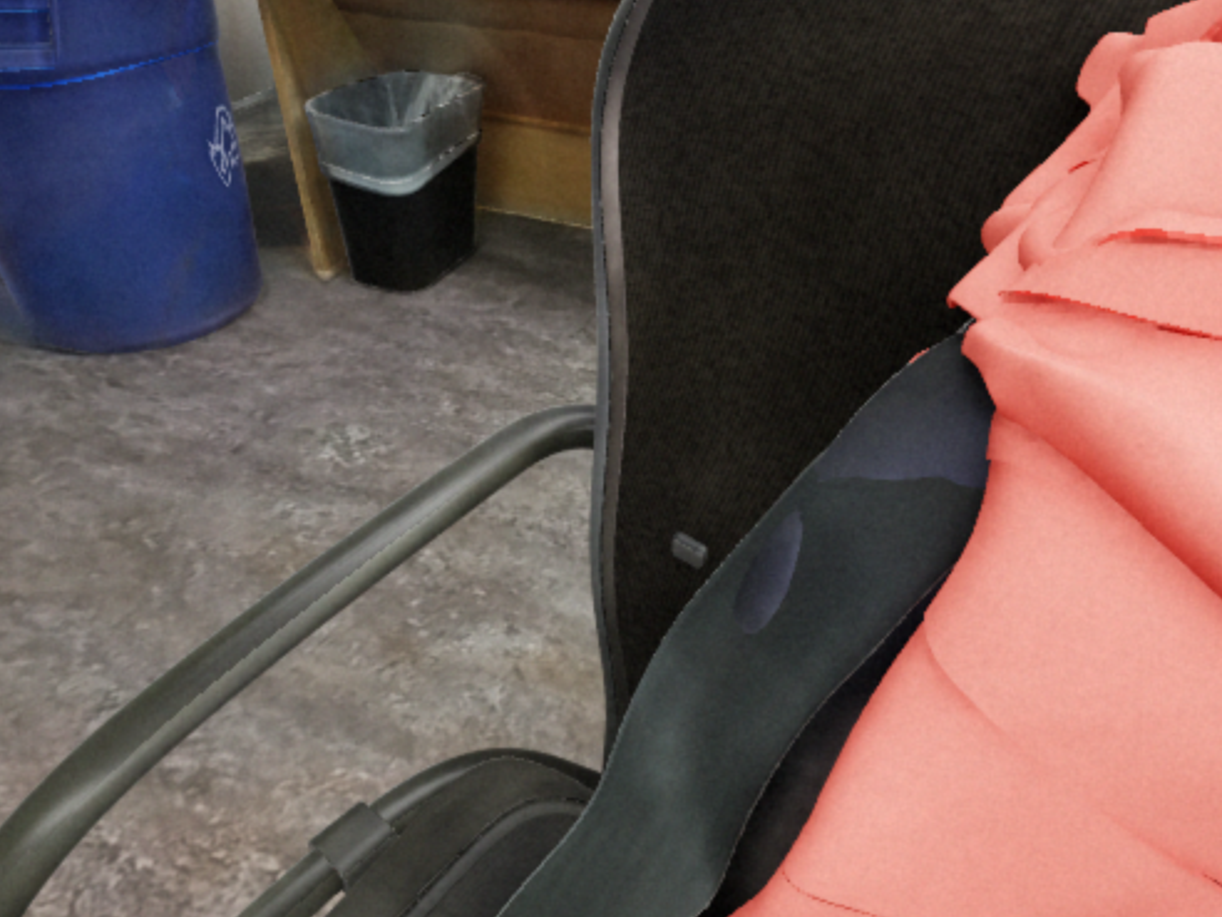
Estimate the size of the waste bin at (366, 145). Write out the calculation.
Real size ≈ 49.0 cm
Edge pixels: (387, 288), (397, 72)
Size in the image = √((397 - 387)² + (288 - 72)²) = 216 px
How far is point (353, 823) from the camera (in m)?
0.512
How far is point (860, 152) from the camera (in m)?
0.420
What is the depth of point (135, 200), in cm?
161.0
